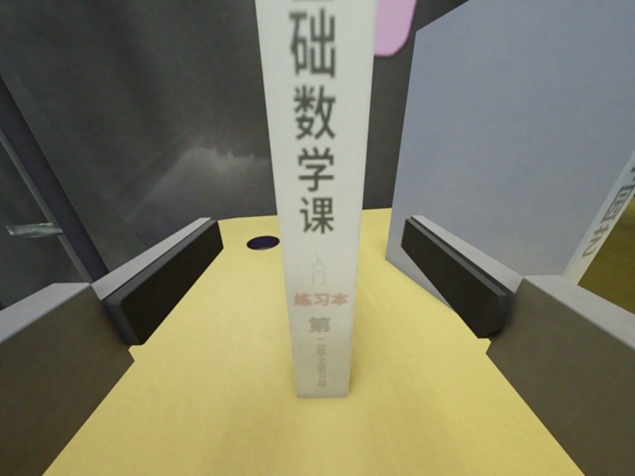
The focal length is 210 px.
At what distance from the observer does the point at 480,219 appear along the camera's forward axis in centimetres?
16.9

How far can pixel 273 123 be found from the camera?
0.231 feet

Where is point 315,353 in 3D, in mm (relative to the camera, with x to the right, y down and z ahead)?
(-1, 67, 120)

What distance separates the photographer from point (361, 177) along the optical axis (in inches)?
3.10

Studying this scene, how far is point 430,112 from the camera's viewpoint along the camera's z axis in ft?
0.637

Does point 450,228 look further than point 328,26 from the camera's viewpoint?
Yes

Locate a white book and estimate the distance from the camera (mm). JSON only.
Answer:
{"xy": [323, 258], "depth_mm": 93}

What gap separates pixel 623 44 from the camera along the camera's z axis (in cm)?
9.7

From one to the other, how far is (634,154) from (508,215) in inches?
2.29

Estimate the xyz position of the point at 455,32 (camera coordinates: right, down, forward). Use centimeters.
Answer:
(10.8, -16.1, 16.3)

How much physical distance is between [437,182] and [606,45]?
0.359 ft

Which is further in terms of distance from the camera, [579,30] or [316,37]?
[579,30]

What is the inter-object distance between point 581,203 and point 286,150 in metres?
0.167

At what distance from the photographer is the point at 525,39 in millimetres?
127

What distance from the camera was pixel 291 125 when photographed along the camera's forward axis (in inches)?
2.78

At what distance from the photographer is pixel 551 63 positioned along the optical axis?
0.119m

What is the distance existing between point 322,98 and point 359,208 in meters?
0.040

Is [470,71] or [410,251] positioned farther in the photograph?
[470,71]
